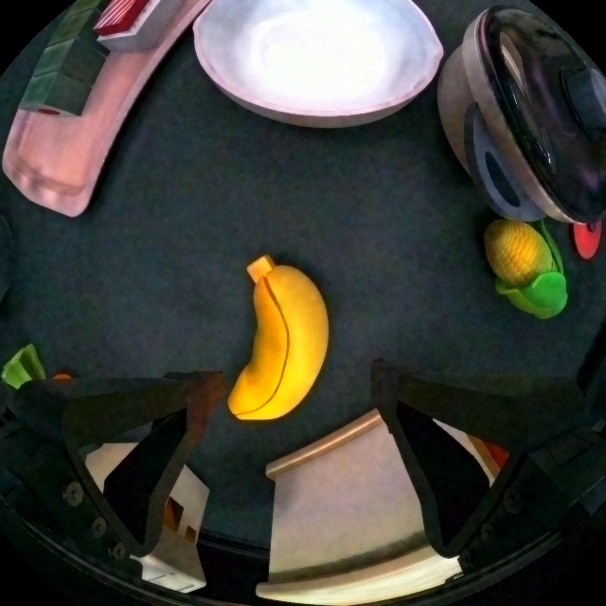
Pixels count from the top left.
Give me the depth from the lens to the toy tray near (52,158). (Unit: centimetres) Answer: I'd say 10 centimeters.
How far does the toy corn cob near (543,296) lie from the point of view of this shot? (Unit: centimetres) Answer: It's 10 centimeters away.
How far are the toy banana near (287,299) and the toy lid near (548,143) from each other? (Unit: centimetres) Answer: Looks like 13 centimeters.
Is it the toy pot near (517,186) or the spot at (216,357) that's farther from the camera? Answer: I'd go with the spot at (216,357).
